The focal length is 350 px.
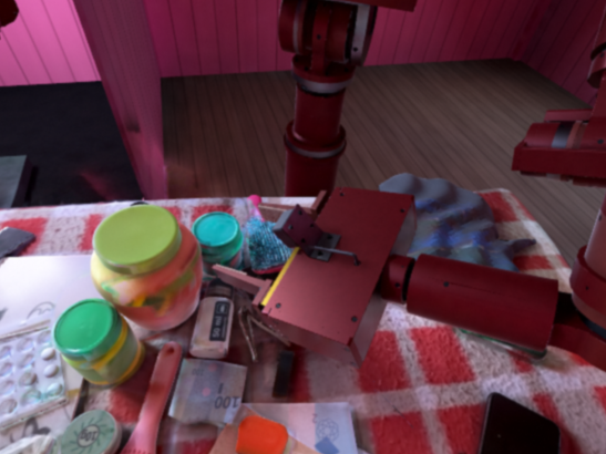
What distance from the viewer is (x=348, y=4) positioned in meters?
0.587

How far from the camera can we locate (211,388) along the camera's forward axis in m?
0.382

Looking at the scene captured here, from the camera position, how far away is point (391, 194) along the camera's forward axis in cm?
30.6

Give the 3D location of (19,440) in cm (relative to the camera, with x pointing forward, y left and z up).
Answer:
(32.5, 27.4, -20.6)

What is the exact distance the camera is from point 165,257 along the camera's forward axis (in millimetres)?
349

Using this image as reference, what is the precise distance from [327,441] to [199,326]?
0.185 metres

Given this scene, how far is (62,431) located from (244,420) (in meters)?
0.182

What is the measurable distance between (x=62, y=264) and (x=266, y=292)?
0.362m

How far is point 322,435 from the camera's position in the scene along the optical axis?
0.359 m

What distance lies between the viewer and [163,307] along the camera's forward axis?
369 mm

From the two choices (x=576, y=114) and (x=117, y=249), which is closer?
(x=117, y=249)

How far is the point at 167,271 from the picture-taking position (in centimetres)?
35.6

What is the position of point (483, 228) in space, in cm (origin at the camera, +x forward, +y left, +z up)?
(54.9, -27.7, -0.3)

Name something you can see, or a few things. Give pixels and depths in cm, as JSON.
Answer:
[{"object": "flat banknote", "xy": [316, 419], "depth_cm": 37.0}, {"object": "large round jar", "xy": [170, 291], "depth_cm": 36.0}]

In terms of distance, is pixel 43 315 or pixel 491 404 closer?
pixel 491 404

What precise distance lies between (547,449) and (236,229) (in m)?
0.422

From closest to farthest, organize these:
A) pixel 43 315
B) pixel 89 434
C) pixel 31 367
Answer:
pixel 89 434 → pixel 31 367 → pixel 43 315

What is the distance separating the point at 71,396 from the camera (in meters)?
0.362
